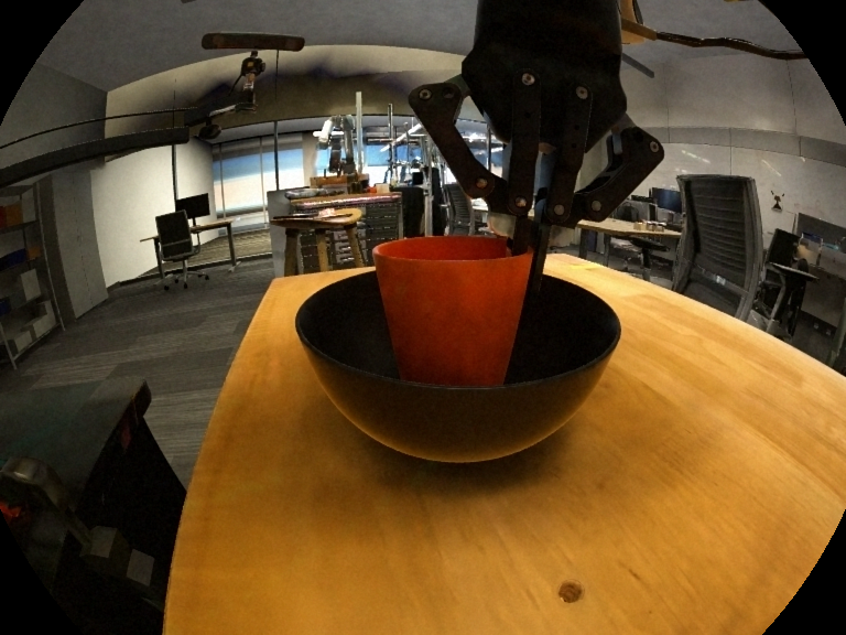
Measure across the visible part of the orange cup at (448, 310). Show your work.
Actual size: about 6.3 cm
Edges: (384, 310), (521, 310)
Size in pixels = 521 - 384 = 137 px
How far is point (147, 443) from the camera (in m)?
0.237
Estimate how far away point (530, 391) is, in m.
0.095
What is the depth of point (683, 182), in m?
1.020
